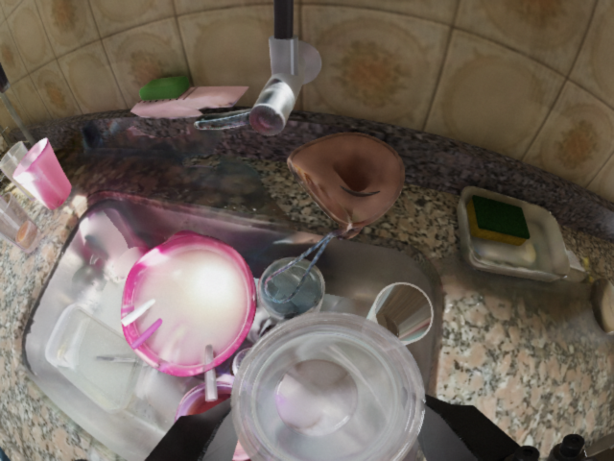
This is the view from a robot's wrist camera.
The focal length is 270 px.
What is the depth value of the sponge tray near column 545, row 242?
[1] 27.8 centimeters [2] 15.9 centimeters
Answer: 1
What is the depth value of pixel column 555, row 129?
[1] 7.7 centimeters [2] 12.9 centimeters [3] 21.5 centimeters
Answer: 3
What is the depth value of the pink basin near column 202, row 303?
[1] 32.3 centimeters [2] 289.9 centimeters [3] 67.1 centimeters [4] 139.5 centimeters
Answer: 1
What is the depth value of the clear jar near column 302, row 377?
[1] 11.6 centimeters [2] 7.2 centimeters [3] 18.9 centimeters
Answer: 3
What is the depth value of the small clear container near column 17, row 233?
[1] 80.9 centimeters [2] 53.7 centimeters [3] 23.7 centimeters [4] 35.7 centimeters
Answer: 3
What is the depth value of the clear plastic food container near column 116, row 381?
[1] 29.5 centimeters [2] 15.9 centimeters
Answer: 1
